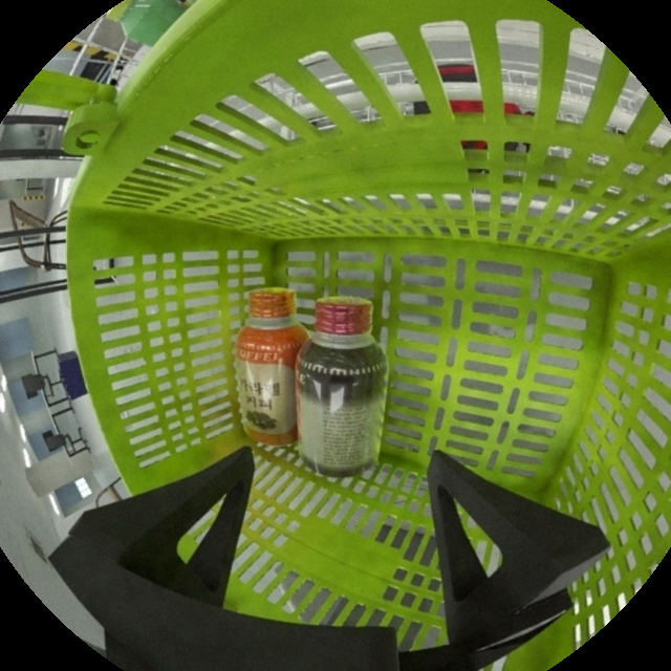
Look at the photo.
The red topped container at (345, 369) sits 16.1 centimeters from the camera.
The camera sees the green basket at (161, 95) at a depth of 3.5 centimeters.
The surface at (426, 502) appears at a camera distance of 17.5 centimeters.
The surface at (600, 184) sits 4.3 centimeters from the camera.
